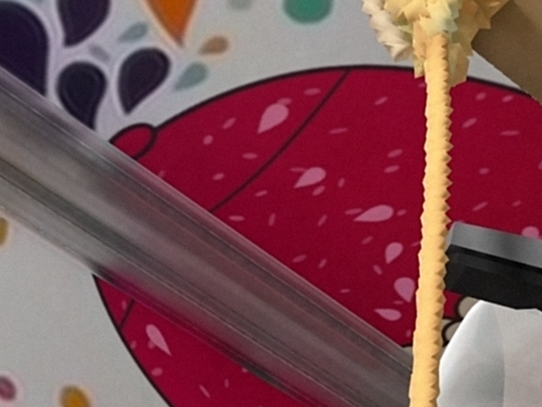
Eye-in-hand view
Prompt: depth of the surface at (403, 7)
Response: Roughly 20.2 cm from the viewpoint.

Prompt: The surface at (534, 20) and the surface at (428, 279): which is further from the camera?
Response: Looks like the surface at (534, 20).

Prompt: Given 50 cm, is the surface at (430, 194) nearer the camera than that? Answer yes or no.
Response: Yes

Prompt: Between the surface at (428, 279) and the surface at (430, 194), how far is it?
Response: Approximately 1.5 cm.

